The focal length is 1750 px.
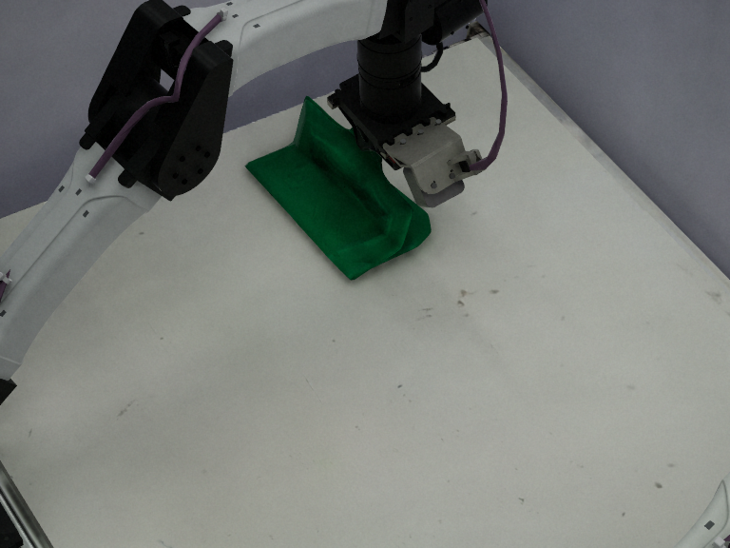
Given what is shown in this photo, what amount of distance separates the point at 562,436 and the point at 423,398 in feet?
0.428

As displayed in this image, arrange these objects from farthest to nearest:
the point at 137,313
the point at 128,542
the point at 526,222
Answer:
the point at 526,222
the point at 137,313
the point at 128,542

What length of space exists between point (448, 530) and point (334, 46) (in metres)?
0.600

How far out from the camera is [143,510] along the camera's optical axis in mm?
1493

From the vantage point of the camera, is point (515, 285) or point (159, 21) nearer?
point (159, 21)

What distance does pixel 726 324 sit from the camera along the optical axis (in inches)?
66.69

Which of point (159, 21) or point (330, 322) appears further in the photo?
point (330, 322)

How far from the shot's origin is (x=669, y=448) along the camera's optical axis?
159.0 centimetres

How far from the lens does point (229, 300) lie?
165.5cm

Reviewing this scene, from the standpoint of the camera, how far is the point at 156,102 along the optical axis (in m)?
1.330

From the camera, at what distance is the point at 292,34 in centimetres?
139.2

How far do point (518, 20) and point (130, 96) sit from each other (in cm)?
66.3

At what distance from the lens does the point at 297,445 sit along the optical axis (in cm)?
155.3

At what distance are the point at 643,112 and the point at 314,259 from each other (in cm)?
37.5

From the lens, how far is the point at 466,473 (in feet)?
5.087

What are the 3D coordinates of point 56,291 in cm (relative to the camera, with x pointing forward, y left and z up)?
(138.6, 24.4, -1.4)

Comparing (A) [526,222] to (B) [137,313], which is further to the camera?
(A) [526,222]

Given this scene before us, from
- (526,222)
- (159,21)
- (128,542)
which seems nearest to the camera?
(159,21)

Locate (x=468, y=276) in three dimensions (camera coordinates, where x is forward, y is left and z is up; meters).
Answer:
(1.704, -0.100, -0.002)

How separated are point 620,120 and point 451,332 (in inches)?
12.93

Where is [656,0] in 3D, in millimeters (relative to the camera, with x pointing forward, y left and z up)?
(1700, -283, 265)

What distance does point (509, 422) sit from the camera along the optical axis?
5.222 ft

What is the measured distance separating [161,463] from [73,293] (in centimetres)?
21.0
